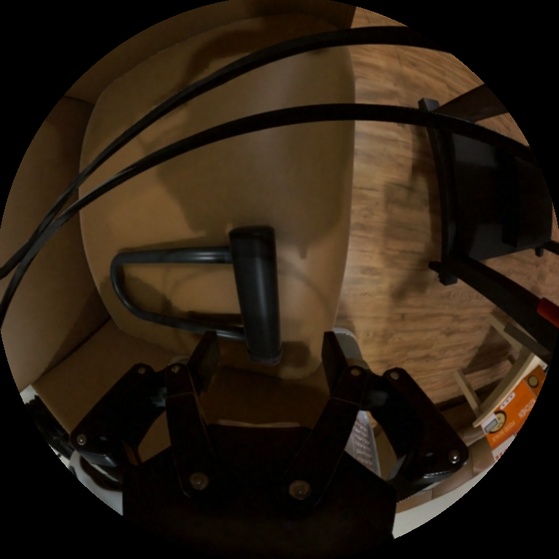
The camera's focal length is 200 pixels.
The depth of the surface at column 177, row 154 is 4 centimeters.
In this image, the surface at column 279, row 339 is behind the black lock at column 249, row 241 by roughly 6 centimeters.
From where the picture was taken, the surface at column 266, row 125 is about 4 centimeters away.
